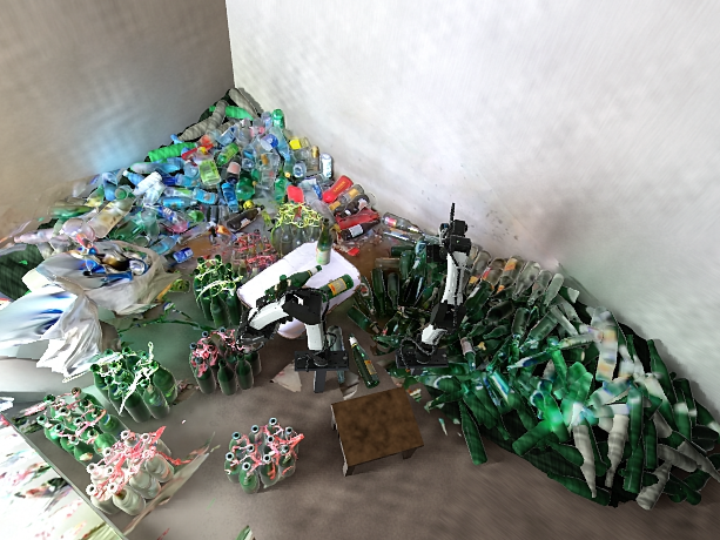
**Question:** Distance of the big white sack at 35,360 from the lens?
**Answer:** Approximately 5.8 feet

**Question:** closer to camera: pixel 406,310 or the low stool at 383,423?
**Answer:** The low stool at 383,423

**Question:** distance from camera to pixel 146,472?
**Answer:** Approximately 5.5 feet

**Question:** distance from camera to pixel 286,331?
**Answer:** Approximately 6.4 feet

**Question:** Tell which is farther away: pixel 337,270 or pixel 303,188.
**Answer:** Pixel 303,188

